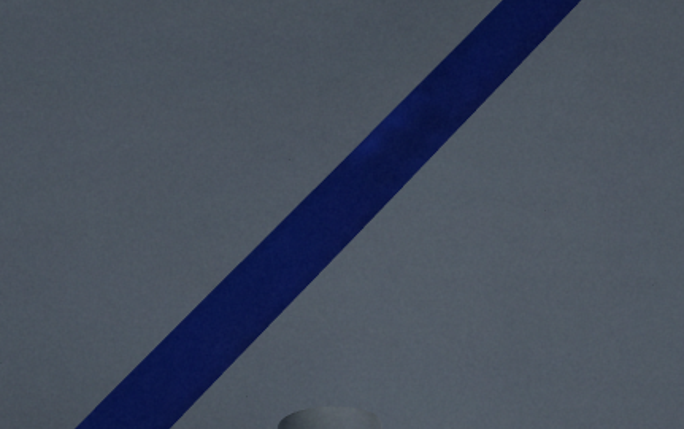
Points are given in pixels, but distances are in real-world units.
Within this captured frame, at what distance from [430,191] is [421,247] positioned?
0.88 inches

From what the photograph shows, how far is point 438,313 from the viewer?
33.3cm

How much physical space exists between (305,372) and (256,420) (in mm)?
22

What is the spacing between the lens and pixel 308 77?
1.262ft

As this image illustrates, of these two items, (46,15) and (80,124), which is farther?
(46,15)

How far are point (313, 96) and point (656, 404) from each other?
163mm

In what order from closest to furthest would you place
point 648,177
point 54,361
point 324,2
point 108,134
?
1. point 54,361
2. point 648,177
3. point 108,134
4. point 324,2

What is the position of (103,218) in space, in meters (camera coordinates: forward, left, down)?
(0.359, 0.086, 0.001)

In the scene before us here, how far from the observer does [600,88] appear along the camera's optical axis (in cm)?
37.4

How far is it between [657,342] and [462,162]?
0.090 meters

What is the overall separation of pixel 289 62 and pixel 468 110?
71 millimetres

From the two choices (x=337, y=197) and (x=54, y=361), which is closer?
(x=54, y=361)

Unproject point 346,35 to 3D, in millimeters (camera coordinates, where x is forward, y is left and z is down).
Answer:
(393, -2, -69)

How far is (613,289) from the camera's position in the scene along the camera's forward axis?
1.096 feet

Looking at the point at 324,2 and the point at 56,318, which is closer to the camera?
the point at 56,318

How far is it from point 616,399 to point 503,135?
4.06 inches

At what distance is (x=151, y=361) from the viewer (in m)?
0.330

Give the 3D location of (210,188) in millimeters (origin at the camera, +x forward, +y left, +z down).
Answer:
(363, 48, -9)

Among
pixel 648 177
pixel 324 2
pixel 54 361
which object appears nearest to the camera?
pixel 54 361

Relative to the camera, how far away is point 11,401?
32.6 cm

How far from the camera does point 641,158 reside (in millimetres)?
358

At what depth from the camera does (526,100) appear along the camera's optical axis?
0.373m

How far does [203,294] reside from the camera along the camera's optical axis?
0.342 meters
